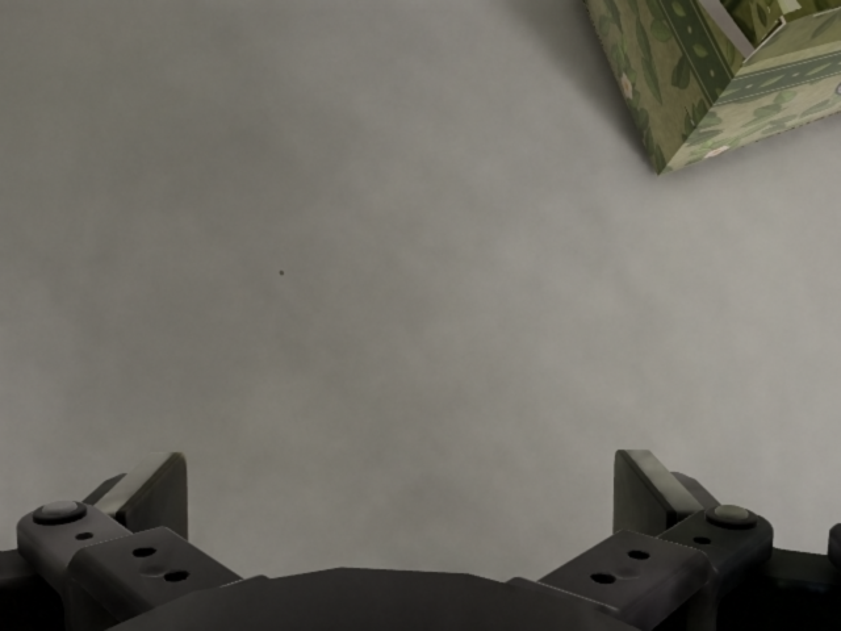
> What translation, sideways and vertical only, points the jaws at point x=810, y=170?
Adjust 16.8cm right and 6.8cm up.
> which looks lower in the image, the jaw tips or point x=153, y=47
The jaw tips are lower in the image.
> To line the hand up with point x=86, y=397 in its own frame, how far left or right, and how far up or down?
Move the gripper 12.9cm left and 2.1cm down.
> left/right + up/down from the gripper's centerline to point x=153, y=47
Shift 11.2cm left and 12.1cm up.
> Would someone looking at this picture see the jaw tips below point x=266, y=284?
Yes.
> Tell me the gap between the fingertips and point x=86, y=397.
Roughly 20.8cm.
